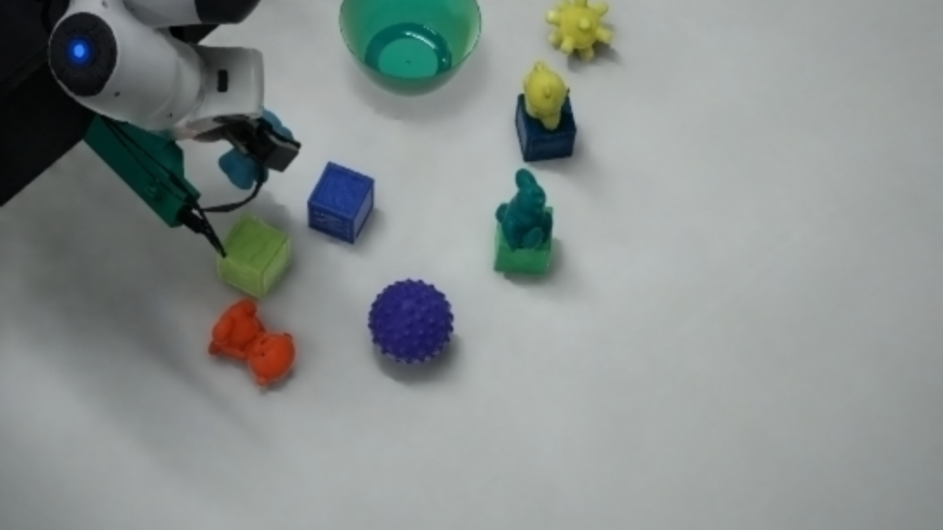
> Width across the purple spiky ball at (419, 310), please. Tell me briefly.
roughly 0.3 feet
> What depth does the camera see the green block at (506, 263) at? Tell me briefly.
7.6 feet from the camera.
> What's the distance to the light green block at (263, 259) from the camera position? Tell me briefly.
It's 7.4 feet away.
